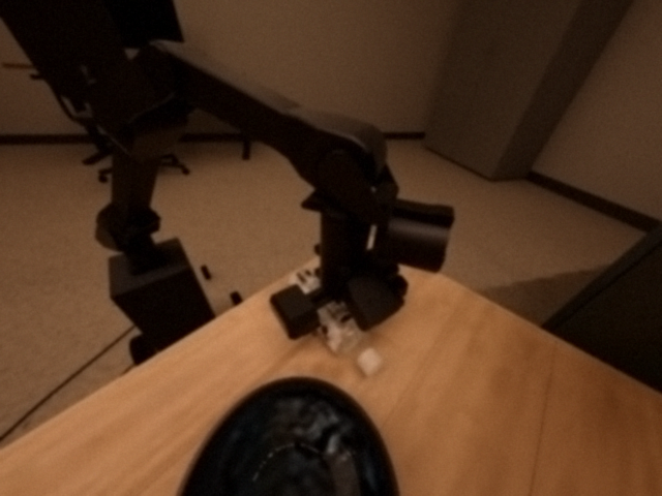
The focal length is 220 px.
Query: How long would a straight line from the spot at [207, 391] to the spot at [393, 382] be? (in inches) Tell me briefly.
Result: It comes to 10.4 inches.
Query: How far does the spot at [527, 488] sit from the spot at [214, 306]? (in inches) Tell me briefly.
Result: My estimate is 39.2 inches.
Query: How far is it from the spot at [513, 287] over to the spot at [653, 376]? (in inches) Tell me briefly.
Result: Around 31.5 inches, point to point.
